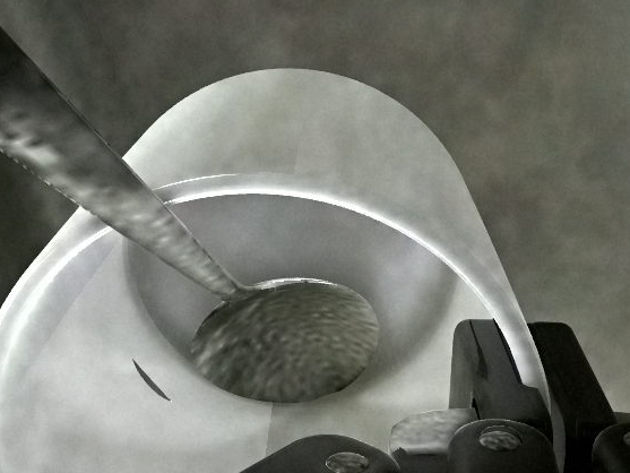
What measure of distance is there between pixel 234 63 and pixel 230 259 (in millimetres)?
125

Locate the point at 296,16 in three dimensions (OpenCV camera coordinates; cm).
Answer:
(-0.6, -6.5, 33.2)

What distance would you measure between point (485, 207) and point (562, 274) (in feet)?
0.12

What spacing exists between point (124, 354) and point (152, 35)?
0.488ft

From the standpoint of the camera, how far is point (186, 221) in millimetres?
223

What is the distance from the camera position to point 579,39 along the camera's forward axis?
33.4 centimetres

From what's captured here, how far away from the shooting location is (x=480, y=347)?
6.02 inches

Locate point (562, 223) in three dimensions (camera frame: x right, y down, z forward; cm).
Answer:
(7.9, -0.4, 35.3)

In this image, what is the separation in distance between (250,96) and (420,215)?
0.183 feet

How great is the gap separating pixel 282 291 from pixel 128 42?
0.16 meters

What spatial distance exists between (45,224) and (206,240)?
0.13 meters

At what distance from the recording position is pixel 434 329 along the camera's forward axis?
226 millimetres

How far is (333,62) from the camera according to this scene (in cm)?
33.7

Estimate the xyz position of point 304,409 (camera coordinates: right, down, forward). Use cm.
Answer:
(-0.2, 3.7, 23.1)

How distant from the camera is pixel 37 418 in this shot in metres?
0.17

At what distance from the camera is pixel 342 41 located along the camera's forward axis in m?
0.33

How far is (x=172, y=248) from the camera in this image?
0.465 feet

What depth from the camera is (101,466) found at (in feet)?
0.59
